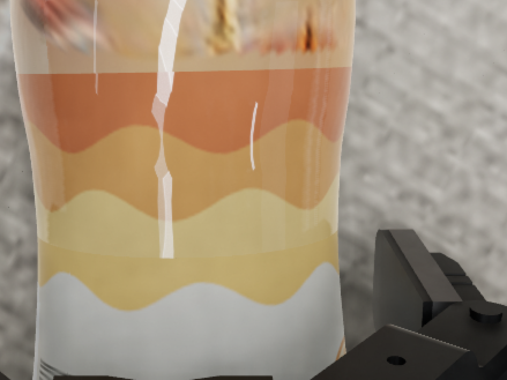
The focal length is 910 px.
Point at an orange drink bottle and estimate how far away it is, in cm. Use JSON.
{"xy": [218, 118], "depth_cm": 15.5}
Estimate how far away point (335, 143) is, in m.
0.173
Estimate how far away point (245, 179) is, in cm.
15.8
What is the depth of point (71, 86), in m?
0.160
